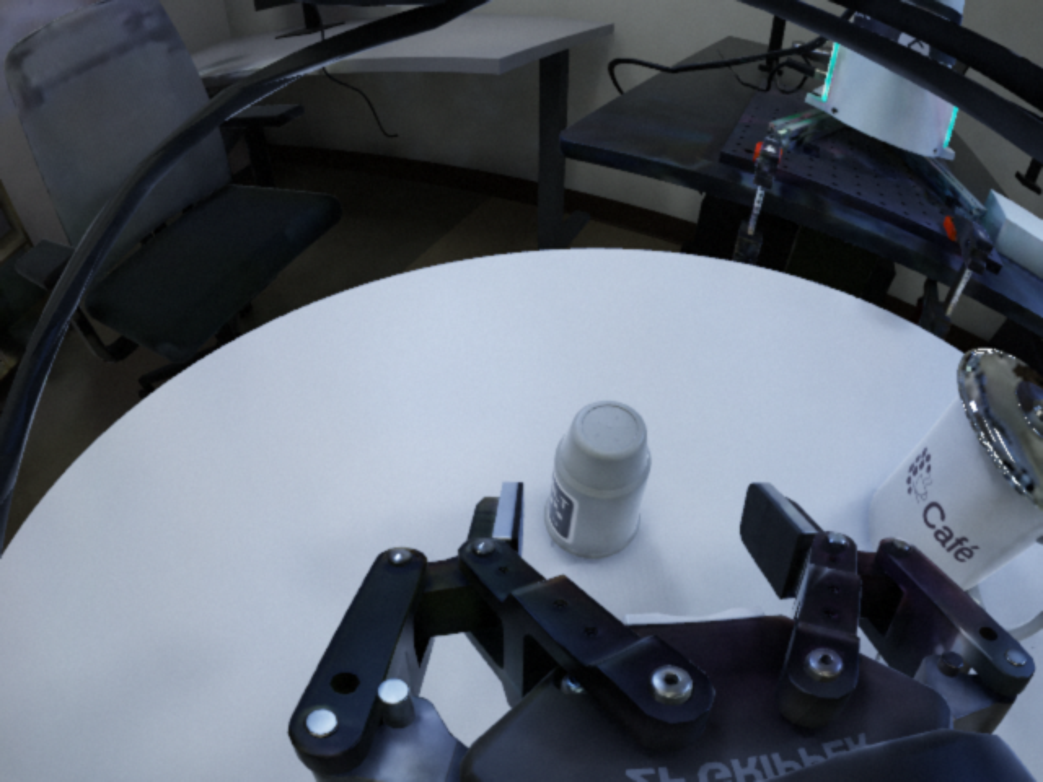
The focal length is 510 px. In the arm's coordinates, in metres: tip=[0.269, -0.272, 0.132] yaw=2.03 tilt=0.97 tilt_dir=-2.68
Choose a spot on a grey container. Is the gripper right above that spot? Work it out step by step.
Grey container: at (574, 507)
Where the gripper would land: (605, 574)
Gap right in the picture ~ -0.017 m
Gap up in the picture ~ 0.014 m
Picture right, in the arm's axes = (cos(yaw), sin(yaw)) = (cos(2.03), sin(2.03)) = (-0.443, 0.896)
Picture up, in the arm's axes = (-sin(yaw), cos(yaw)) = (-0.896, -0.443)
Move = gap right * picture right + gap up * picture up = -0.017 * (-0.443, 0.896) + 0.014 * (-0.896, -0.443) = (-0.005, -0.021) m
Goal = tip + move = (0.269, -0.272) + (-0.005, -0.021) = (0.264, -0.293) m
Distance to move = sqrt((-0.005)**2 + (-0.021)**2) = 0.022 m
Lined up (within 0.02 m)? 0.022 >= 0.02, so no
